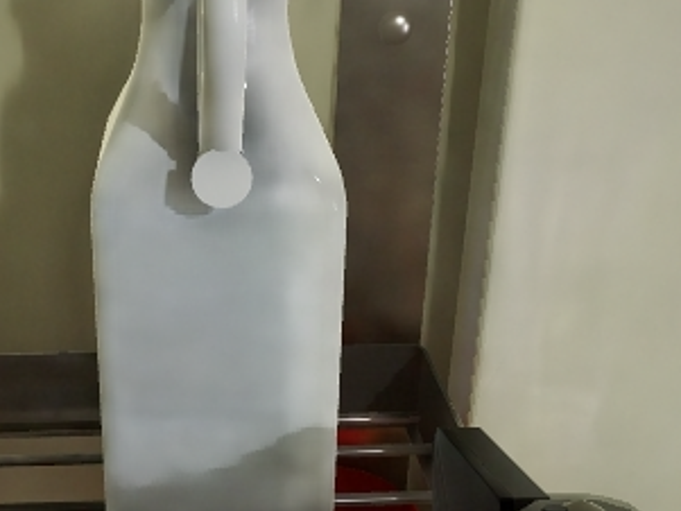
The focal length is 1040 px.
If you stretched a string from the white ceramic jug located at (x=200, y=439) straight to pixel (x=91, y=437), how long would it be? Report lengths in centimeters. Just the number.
9.0
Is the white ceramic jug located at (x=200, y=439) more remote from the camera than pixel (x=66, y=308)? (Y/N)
N
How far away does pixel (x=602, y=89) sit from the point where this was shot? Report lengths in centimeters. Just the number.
24.1
